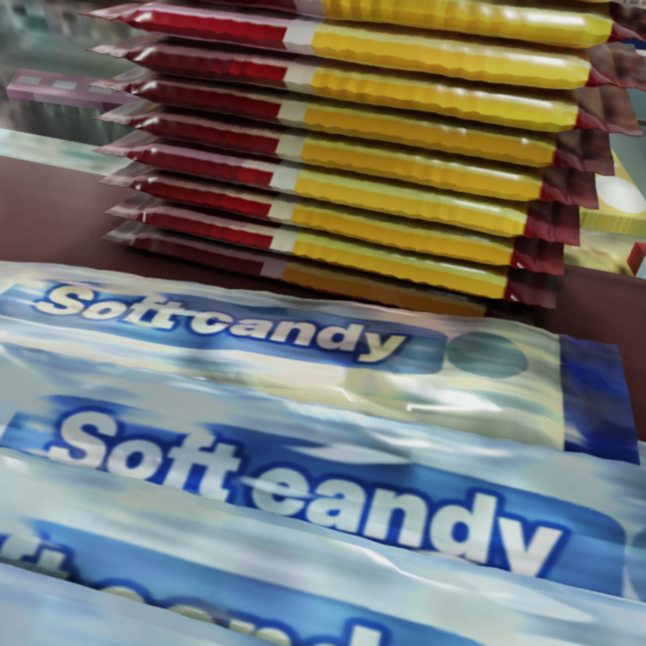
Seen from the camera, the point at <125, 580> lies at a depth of 7.2 cm.
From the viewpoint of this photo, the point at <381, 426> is 9.2 cm away.
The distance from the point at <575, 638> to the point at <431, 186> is 10.2 cm.
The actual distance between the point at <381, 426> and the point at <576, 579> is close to 3.5 cm.
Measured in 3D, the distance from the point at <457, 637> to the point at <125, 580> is 4.2 cm.
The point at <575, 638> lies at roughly 6.8 cm from the camera.
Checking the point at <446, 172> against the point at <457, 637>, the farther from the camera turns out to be the point at <446, 172>.
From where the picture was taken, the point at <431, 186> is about 14.0 cm away.
